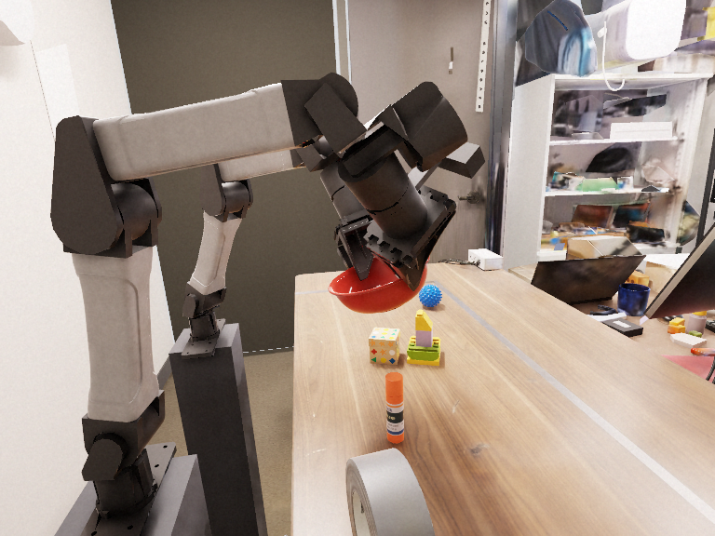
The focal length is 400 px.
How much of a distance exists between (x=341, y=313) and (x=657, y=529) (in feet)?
2.552

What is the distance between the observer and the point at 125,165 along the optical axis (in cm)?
37.6

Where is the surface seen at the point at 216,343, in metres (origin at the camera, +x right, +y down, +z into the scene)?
(-0.337, 0.181, 0.958)

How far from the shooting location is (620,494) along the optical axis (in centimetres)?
49.4

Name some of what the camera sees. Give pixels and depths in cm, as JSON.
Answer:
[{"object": "patterned cube", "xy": [383, 350], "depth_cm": 81.6}, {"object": "laptop", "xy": [590, 280], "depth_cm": 131.7}, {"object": "orange glue stick", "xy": [397, 417], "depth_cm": 58.5}, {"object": "dark blue mug", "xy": [629, 304], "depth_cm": 126.4}]

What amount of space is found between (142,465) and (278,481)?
1.357 meters

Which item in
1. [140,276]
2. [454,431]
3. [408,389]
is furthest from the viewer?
[408,389]

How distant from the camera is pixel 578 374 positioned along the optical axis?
0.755 m

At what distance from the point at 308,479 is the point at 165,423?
74.94 inches

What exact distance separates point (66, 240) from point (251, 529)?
1.022 m

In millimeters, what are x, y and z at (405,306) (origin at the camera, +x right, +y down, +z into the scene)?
(135, 109, 1129)

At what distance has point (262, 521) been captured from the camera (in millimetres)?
1178

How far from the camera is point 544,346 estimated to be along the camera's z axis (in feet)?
2.841

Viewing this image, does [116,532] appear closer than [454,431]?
Yes

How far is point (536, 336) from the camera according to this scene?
0.914 metres

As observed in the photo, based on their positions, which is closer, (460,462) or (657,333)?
(460,462)

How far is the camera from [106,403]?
0.449 meters

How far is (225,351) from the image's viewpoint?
944 millimetres
